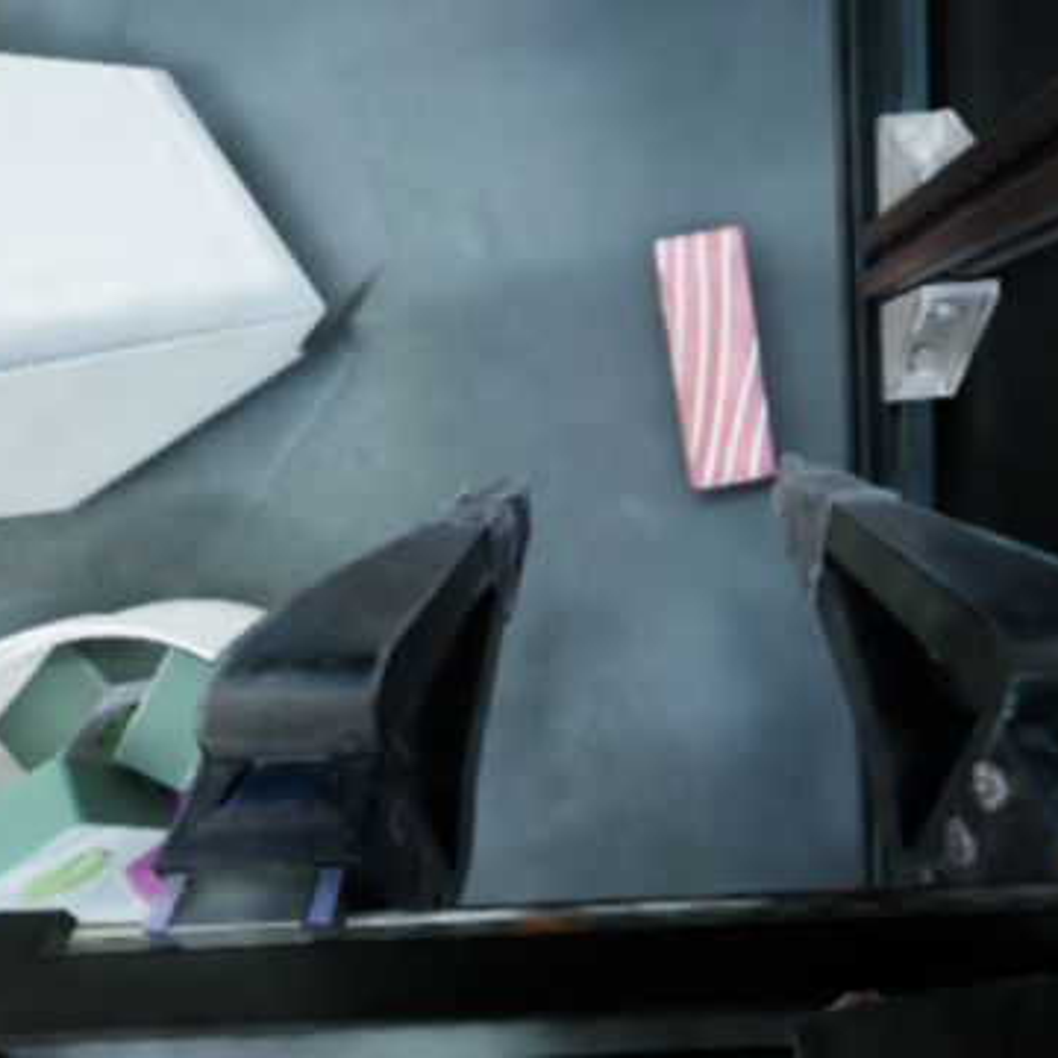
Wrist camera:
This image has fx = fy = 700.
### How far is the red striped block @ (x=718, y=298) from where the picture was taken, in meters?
0.210 m

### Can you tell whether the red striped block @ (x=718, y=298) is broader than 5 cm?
no

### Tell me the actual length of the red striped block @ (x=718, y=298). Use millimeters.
76 mm

